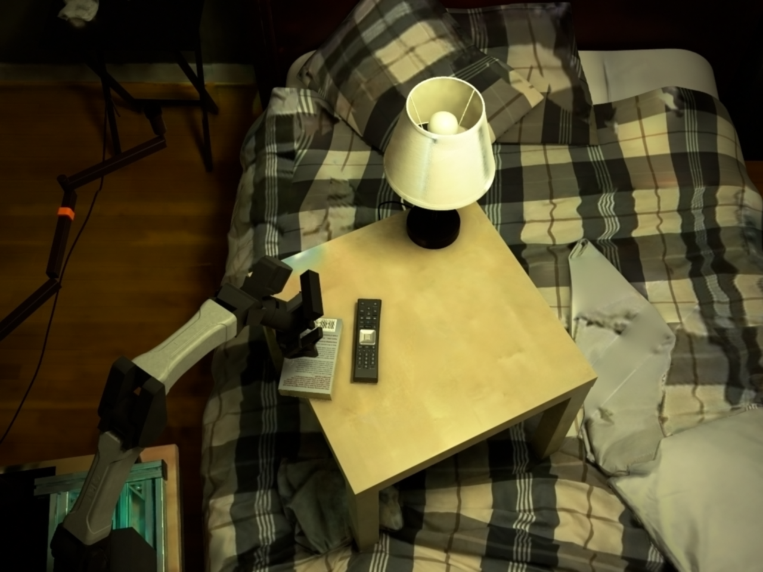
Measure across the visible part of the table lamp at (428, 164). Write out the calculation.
True span ≈ 21.7 cm
Opposite edges: (383, 172), (492, 153)
Span in the image = √((492 - 383)² + (172 - 153)²) = 111 px
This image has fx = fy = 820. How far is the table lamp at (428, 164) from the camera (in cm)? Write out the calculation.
Distance = focal length · true span / span in the image = 820 · 21.7 / 111 = 160.3 cm
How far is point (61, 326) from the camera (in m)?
2.94
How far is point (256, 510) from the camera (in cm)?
193.5
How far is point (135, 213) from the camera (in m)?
3.18
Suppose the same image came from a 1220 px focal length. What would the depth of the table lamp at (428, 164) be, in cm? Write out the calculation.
Distance = focal length · true span / span in the image = 1220 · 21.7 / 111 = 238.5 cm
